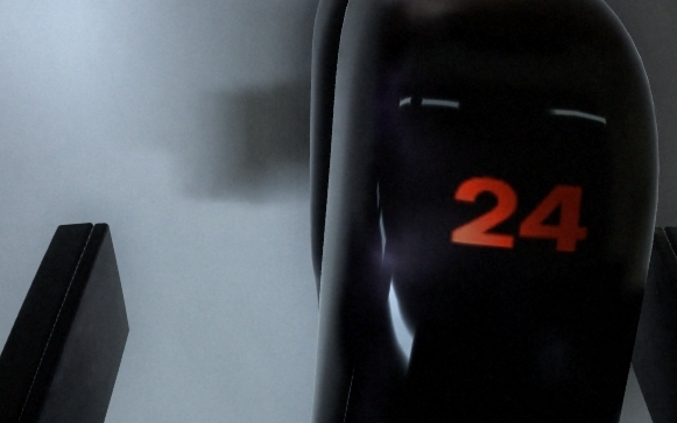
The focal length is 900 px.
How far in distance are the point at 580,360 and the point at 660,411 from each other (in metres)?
0.025

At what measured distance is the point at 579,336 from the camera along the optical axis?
3.98 inches

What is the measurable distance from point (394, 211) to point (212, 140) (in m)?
0.058

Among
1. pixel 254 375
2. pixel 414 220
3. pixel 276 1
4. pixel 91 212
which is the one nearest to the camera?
pixel 414 220

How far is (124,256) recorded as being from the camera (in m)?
0.161

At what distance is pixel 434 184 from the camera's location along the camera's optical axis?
0.096 meters

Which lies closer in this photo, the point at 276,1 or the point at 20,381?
the point at 20,381

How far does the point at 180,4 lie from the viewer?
0.135 m

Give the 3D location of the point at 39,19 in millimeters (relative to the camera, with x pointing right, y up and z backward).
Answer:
(-46, 29, -137)

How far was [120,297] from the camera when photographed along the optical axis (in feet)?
0.430

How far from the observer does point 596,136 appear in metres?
0.095

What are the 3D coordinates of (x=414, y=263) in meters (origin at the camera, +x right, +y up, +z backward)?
(0.008, -0.006, -0.099)

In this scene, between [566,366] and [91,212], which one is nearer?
[566,366]

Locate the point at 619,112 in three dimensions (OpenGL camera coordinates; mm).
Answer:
(30, 11, -96)

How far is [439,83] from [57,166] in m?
0.080

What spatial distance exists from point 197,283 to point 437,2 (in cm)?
8.3

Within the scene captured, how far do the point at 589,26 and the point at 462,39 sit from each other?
14 mm

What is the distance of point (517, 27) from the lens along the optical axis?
0.098 m

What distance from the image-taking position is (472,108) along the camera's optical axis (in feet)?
0.312

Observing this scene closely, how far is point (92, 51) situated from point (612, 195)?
0.084 m

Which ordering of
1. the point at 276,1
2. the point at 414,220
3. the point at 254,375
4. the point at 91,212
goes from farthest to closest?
the point at 254,375 → the point at 91,212 → the point at 276,1 → the point at 414,220

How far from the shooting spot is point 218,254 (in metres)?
0.161

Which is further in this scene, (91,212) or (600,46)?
(91,212)
